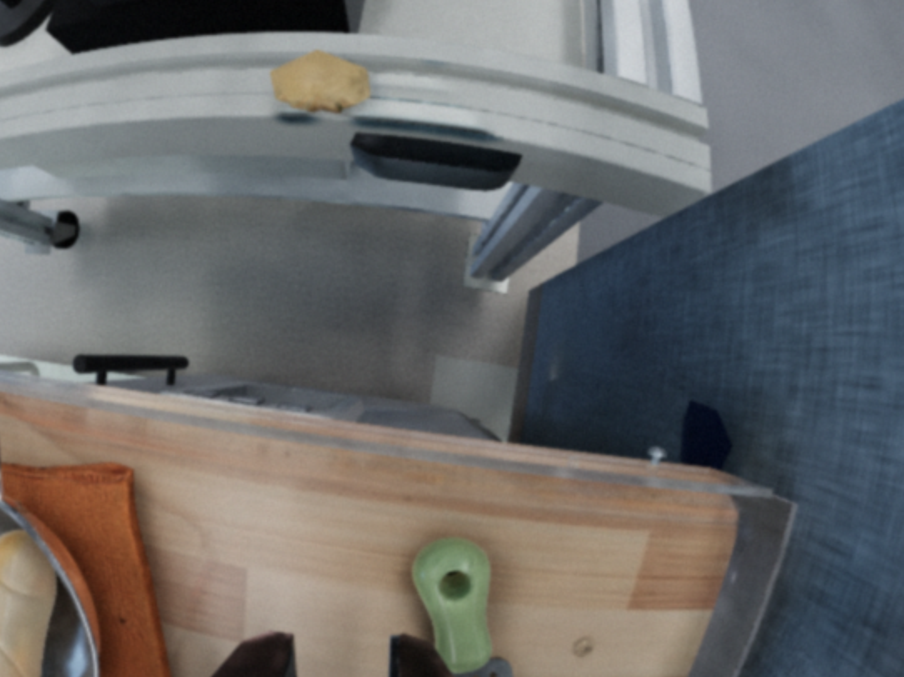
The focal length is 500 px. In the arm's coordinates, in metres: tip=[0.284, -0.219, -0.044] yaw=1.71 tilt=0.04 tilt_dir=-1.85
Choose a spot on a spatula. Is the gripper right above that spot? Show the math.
Spatula: pixel (459, 621)
Spot straight below the gripper: (357, 591)
Gap right in the picture ≈ 0.031 m
Gap up in the picture ≈ 0.000 m
Picture right, in the arm's axes = (cos(yaw), sin(yaw)) = (cos(1.71), sin(1.71)) = (-0.139, 0.990)
Picture up, in the arm's axes = (-sin(yaw), cos(yaw)) = (-0.990, -0.139)
Move = gap right × picture right + gap up × picture up = 0.031 × (-0.139, 0.990) + 0.000 × (-0.990, -0.139) = (-0.004, 0.031) m
Goal = tip + move = (0.284, -0.219) + (-0.004, 0.031) = (0.280, -0.188) m
Distance to move = √((-0.004)² + 0.031²) = 0.031 m
Lined up (within 0.02 m)? 0.031 ≥ 0.02, so no
